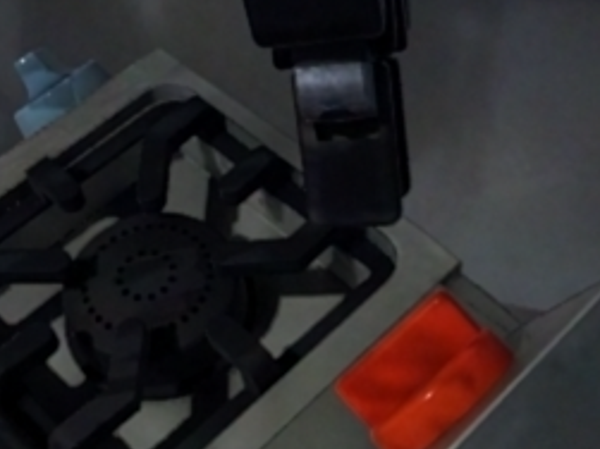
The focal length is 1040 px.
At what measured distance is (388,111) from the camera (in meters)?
0.238

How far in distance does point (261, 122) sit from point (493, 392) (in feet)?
0.541

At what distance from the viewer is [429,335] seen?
26.2 cm

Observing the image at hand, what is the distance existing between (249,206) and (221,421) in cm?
10.2

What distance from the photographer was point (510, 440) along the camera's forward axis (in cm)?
13.8

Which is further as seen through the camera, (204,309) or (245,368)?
(204,309)

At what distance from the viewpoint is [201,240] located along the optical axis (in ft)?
1.164

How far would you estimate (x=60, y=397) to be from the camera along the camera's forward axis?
0.354 meters

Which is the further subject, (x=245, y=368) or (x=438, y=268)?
(x=438, y=268)

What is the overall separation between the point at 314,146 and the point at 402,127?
4.1 cm

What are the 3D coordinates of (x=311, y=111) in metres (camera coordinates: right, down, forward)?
(0.003, -0.025, 0.230)

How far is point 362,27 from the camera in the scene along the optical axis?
0.690 ft

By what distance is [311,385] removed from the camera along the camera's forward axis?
31.3cm

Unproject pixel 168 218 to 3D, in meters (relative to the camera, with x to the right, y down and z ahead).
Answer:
(-0.045, -0.002, 0.362)

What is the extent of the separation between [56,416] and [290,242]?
9.9 cm

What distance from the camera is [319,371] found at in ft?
1.034

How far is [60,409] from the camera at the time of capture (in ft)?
1.154

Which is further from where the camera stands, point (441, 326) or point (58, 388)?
point (58, 388)

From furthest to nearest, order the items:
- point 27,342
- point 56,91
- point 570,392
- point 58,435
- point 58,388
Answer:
point 56,91
point 58,388
point 27,342
point 58,435
point 570,392

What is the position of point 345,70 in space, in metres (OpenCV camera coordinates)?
(0.010, -0.033, 0.226)

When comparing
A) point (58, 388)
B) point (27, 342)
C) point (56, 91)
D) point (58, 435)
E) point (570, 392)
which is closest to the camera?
point (570, 392)

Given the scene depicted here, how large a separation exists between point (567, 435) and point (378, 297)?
7.53 inches

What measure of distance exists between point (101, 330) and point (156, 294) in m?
0.021
